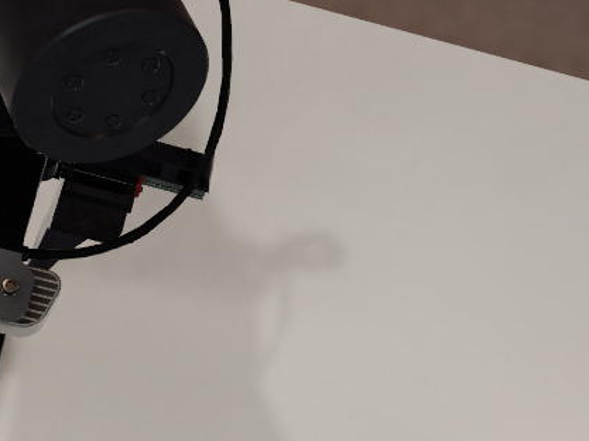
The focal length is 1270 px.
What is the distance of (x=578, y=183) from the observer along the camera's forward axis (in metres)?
0.709

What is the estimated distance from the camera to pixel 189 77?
0.382 metres

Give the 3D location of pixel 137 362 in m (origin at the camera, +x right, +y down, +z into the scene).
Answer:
(-0.076, 0.069, 0.610)

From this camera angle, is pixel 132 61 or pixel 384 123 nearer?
pixel 132 61

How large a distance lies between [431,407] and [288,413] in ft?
0.241

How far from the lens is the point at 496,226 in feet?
2.251

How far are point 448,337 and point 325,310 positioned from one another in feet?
0.215

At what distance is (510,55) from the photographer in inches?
65.87

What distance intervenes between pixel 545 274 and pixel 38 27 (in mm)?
396

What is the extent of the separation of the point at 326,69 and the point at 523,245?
0.469ft

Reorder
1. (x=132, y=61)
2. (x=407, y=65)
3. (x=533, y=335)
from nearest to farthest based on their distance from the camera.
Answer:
(x=132, y=61) → (x=533, y=335) → (x=407, y=65)

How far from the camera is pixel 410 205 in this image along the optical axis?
0.679 m

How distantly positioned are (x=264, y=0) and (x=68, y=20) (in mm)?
369

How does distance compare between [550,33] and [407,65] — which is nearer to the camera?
[407,65]

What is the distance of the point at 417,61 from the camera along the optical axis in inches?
28.21

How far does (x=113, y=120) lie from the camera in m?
0.384

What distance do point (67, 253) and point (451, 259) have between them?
0.904 ft

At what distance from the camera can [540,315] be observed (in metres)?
0.671

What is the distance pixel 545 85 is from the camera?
28.75 inches

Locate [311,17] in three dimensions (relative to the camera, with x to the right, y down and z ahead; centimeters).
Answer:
(0.9, -11.3, 71.2)

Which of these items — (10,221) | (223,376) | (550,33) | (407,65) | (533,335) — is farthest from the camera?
(550,33)

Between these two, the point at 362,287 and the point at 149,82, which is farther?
the point at 362,287

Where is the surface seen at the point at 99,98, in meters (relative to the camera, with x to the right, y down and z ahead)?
(-0.058, -0.036, 0.374)
